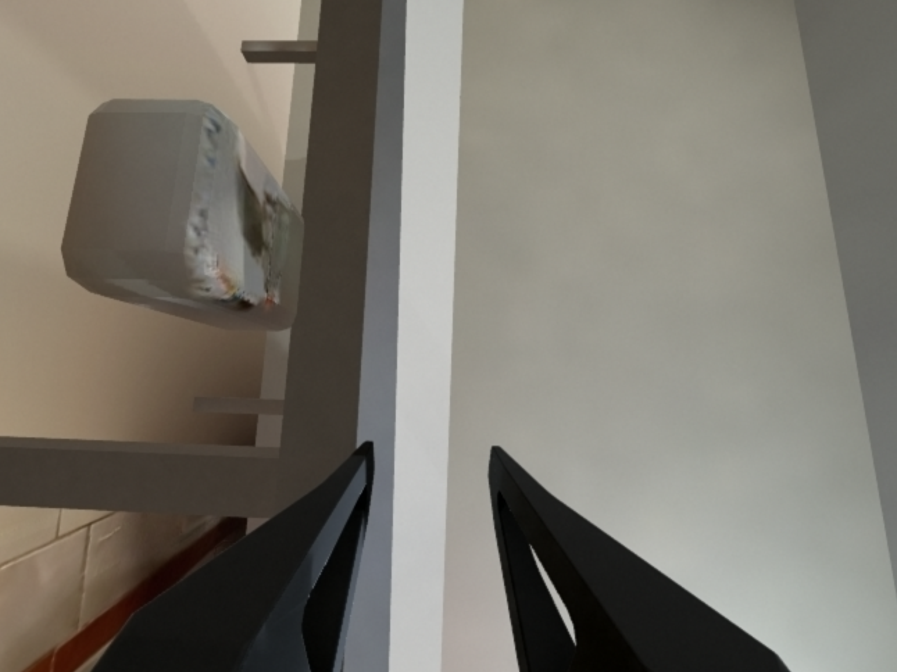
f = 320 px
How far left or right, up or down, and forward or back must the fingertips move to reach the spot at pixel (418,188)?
0.6 centimetres left, 9.0 centimetres up and 1.4 centimetres forward in the hand's frame.
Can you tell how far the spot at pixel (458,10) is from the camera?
Close to 9.3 centimetres.
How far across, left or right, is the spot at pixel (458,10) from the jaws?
It comes to 0.5 centimetres right.
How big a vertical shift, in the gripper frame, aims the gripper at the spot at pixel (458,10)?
Target offset 13.8 centimetres up.
